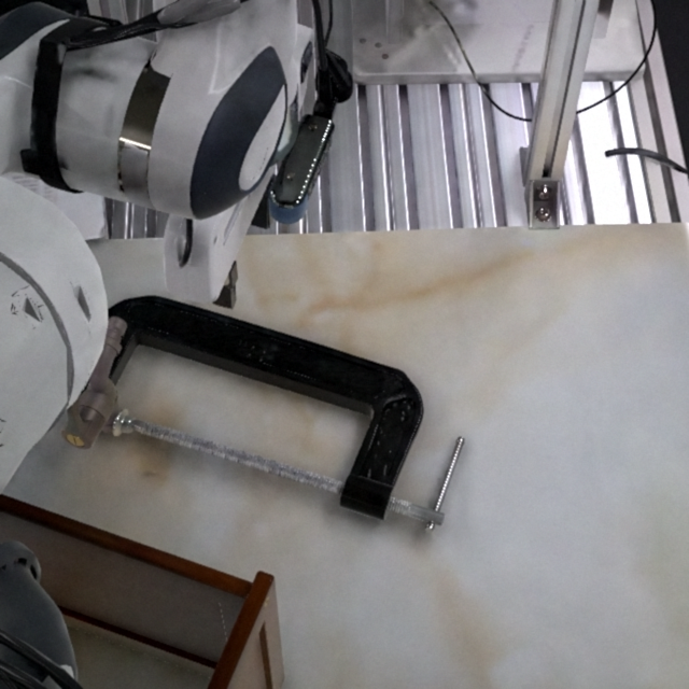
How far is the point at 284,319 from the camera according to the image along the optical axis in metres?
1.250

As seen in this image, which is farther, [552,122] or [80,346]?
[552,122]

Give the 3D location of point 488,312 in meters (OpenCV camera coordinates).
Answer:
(0.126, -0.028, 1.254)

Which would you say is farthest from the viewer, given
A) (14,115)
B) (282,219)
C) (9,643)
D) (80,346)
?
(282,219)

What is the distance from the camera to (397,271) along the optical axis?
1.277 meters

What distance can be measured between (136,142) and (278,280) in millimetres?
476

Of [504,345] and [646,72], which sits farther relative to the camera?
[646,72]

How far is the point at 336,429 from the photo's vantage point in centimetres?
119.3

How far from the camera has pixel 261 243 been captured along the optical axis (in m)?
1.293

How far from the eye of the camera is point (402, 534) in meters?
1.142

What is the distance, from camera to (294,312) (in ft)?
4.112

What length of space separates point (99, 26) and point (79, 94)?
0.054m

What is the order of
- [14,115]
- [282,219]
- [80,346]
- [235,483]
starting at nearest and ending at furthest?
[80,346], [14,115], [282,219], [235,483]

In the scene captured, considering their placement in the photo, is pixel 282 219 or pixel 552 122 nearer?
pixel 282 219

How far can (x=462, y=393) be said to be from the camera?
47.68 inches

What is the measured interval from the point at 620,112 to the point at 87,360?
0.862m

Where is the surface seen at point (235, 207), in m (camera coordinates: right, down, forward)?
(-0.074, -0.093, 0.973)

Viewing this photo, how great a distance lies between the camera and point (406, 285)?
49.96 inches

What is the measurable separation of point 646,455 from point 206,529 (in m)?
0.366

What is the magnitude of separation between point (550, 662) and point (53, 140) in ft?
1.816

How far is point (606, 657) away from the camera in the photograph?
1.089m

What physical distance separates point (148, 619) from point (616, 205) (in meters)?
0.586

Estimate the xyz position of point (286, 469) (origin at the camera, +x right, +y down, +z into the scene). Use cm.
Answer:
(-4.6, 10.1, 114.7)
